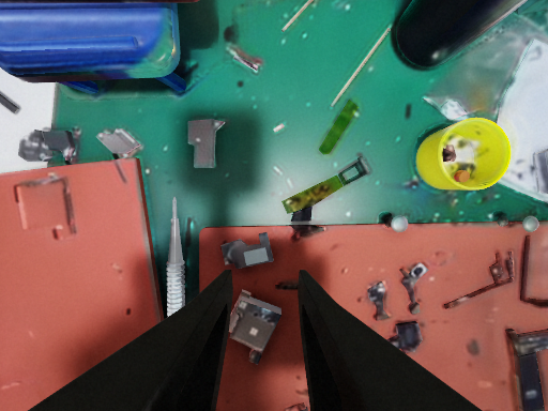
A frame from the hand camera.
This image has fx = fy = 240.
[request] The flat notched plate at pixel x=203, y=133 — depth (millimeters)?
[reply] 158 millimeters
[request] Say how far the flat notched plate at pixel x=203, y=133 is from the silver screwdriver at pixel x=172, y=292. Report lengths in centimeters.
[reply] 10.4 centimeters
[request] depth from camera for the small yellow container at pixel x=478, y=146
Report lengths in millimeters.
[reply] 154 millimeters
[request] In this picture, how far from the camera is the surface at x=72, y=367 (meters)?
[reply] 0.160 meters
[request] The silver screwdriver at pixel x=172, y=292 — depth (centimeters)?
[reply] 15.4 centimeters
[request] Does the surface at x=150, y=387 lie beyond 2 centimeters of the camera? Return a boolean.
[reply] true
